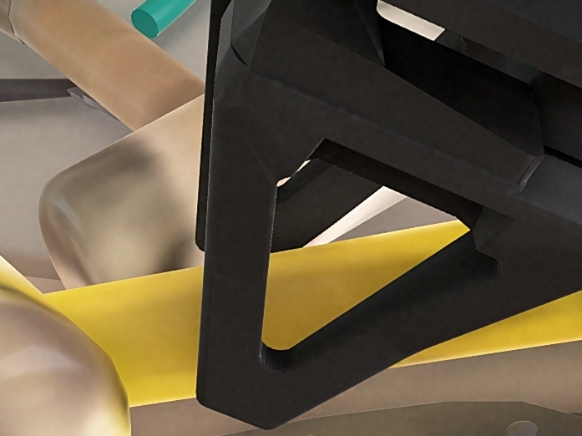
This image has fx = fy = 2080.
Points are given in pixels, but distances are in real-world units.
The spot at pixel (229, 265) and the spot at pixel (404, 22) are 10.8 cm apart.
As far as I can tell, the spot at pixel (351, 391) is 38.0 cm from the camera.
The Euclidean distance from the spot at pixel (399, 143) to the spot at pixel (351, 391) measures 10.1 cm.
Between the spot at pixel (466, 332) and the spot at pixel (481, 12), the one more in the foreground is the spot at pixel (481, 12).
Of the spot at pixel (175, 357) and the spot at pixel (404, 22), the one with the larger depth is the spot at pixel (404, 22).
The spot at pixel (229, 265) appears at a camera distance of 31.8 cm.
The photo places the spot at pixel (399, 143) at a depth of 28.8 cm.
